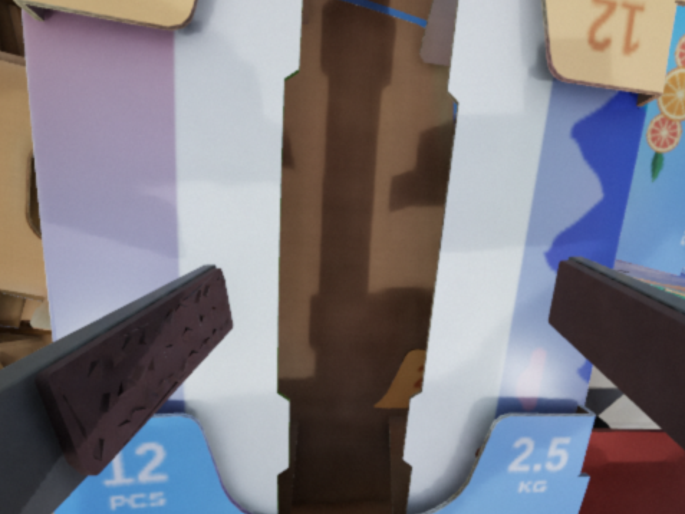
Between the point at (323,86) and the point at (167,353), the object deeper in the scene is the point at (323,86).
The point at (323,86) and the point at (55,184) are 154 mm apart.
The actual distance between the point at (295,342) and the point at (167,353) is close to 168 mm.
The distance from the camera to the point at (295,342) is 234 mm.
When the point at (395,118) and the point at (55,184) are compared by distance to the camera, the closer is the point at (55,184).
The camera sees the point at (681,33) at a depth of 241 mm.
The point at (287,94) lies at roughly 230 mm from the camera.
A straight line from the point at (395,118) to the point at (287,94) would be 70 mm long.
